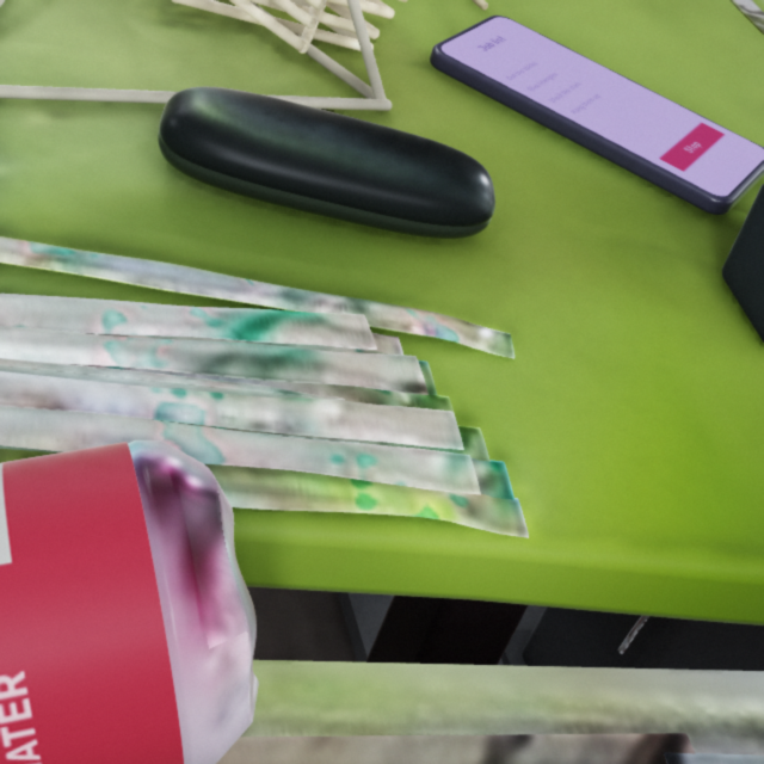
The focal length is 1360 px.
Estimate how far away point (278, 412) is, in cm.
40.9
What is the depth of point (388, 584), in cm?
40.9
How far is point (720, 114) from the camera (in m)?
0.683
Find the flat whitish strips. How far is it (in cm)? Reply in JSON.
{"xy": [152, 399], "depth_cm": 39.9}
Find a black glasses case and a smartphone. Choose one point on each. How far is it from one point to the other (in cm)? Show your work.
Black glasses case: pixel (192, 129), depth ~ 48.9 cm
Smartphone: pixel (591, 118), depth ~ 62.0 cm
Difference in the image plane ~ 16.6 cm
Depth difference = 62.0 - 48.9 = 13.1 cm
Distance = sqrt(difference in the image plane**2 + depth difference**2) = sqrt(16.6**2 + 13.1**2) = 21.1 cm
